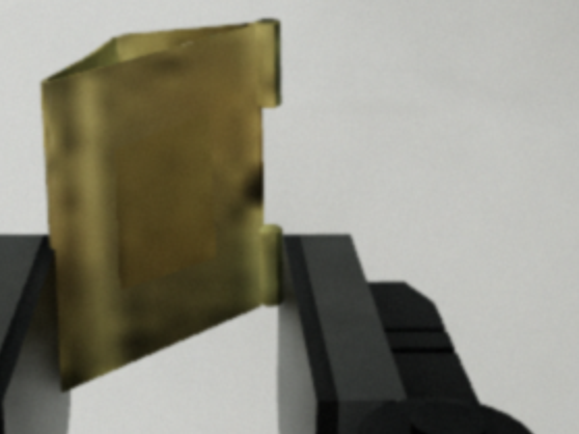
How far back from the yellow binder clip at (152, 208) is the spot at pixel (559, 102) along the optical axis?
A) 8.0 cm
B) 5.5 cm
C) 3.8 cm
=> A)
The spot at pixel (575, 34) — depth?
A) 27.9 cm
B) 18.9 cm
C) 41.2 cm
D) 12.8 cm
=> B)
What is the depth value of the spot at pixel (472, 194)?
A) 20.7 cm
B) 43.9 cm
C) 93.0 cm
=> A)
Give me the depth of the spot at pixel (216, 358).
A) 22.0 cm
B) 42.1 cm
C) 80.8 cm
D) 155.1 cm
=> A)
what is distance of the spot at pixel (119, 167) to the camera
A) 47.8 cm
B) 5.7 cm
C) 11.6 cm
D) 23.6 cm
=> C)
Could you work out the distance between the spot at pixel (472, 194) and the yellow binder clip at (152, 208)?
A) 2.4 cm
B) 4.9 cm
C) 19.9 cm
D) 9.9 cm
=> D)
